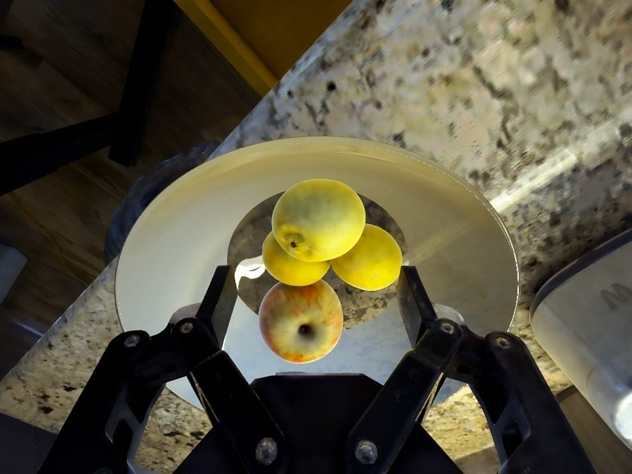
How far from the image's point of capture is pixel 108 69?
3.363 feet

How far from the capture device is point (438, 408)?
18.02 inches

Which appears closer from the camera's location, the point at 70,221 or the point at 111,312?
the point at 111,312

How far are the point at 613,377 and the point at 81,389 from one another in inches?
24.28

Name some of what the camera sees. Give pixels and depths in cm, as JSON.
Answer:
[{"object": "pale yellow fruit", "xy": [310, 205], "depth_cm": 19.7}]

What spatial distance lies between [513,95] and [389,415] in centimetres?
25.9

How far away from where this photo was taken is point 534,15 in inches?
8.26

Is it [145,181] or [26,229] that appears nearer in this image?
[145,181]

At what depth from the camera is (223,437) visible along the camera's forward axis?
0.281 ft

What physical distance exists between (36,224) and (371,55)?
5.581 feet

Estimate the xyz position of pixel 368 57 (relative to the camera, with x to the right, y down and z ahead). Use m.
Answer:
(0.039, -0.133, 0.223)

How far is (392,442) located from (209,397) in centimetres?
5.3

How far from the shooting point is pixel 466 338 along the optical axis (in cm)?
11.8

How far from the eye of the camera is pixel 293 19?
34.6 centimetres

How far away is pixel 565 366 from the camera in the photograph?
0.953 feet

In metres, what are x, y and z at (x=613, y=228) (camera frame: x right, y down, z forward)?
(0.294, -0.008, 0.297)

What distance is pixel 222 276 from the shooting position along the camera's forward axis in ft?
0.48

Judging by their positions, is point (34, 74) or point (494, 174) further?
point (34, 74)
